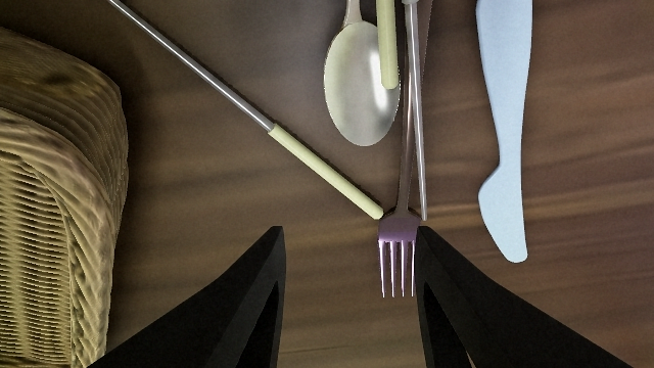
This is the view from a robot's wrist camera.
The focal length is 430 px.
**Farther one, the spot at x=384, y=50 or the light blue knife seen at x=501, y=212?**
light blue knife seen at x=501, y=212

**The cream-handled chopstick seen at x=284, y=137 — depth (centimeters)? Digits only.**
20.3

**how far behind the white-handled chopstick seen at x=415, y=70, depth-wise, is the purple fork seen at x=392, y=233 (centimeters)? Digits only.**
7.7

**Which one is more distant from the lens: the spot at x=281, y=260 or the spot at x=459, y=65?**
spot at x=459, y=65

**Is the spot at x=144, y=297 or the spot at x=449, y=196 the nearer one?**
spot at x=449, y=196

